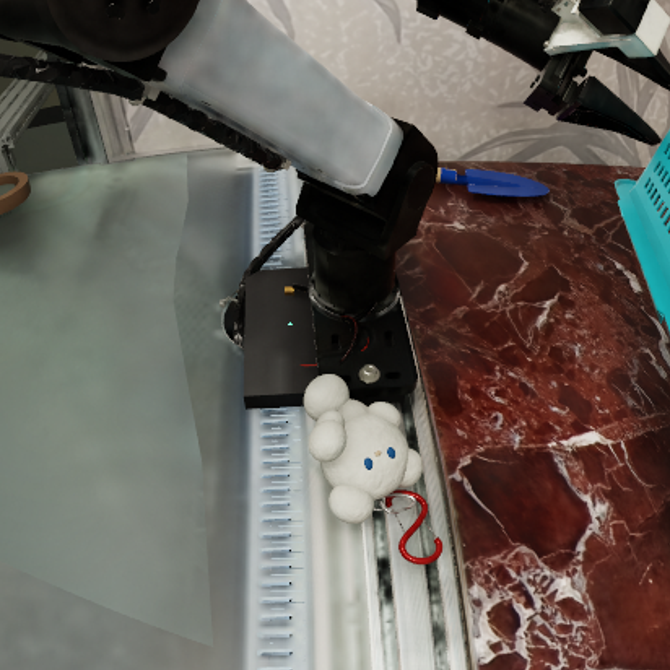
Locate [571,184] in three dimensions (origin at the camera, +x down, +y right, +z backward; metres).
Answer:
(-0.175, 0.282, -0.652)

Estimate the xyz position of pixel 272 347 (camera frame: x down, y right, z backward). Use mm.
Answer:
(9, -47, -447)

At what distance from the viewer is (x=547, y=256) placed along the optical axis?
0.557 m

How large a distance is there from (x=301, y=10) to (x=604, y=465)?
1.785 ft

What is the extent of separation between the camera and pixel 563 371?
1.498 ft

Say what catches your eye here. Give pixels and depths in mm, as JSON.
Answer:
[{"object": "white plush toy", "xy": [348, 439], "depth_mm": 363}]

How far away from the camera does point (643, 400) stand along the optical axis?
436 millimetres

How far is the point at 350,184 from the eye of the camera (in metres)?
0.353

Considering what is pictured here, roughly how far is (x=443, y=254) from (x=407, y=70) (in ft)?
0.860

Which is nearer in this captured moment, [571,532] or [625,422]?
[571,532]

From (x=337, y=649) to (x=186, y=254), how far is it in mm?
384

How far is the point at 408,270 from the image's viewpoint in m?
0.538

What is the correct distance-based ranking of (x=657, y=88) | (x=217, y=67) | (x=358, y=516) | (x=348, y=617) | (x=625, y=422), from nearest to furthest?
(x=217, y=67), (x=348, y=617), (x=358, y=516), (x=625, y=422), (x=657, y=88)

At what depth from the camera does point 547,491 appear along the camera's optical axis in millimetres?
383

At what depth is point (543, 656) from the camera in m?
0.305

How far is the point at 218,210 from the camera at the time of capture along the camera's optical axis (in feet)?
1.976

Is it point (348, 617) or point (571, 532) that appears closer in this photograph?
point (348, 617)

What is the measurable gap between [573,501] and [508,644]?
0.111 m
